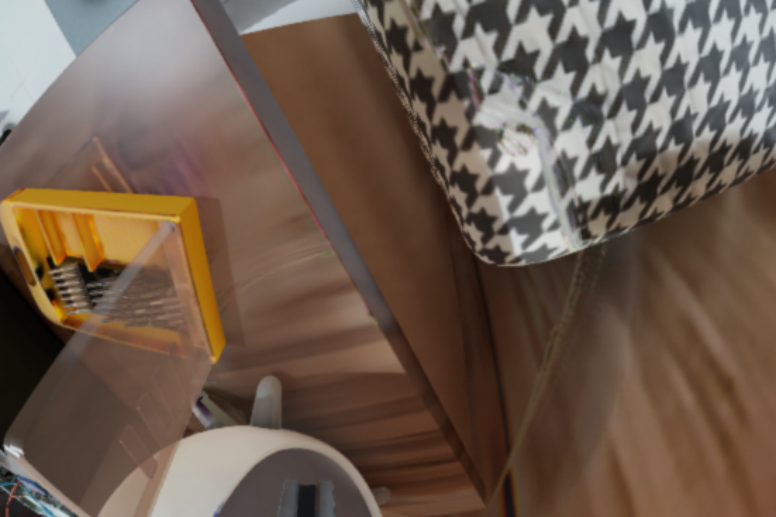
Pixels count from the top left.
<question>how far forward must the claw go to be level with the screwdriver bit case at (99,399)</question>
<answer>0.9 centimetres along the approach axis.</answer>
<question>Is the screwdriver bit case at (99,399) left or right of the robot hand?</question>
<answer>Looks like left.</answer>
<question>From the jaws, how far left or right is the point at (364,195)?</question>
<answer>3.1 centimetres to the right.</answer>
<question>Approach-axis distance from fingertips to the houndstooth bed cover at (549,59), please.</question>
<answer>Estimated 15.2 centimetres.</answer>
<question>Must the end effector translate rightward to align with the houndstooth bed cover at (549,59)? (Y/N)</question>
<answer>Y</answer>
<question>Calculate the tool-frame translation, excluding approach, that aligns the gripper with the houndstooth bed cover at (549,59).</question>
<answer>It's 14.5 centimetres to the right and 16.4 centimetres up in the gripper's frame.</answer>
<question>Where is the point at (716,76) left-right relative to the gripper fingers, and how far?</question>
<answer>Something like 28.7 centimetres to the right.</answer>
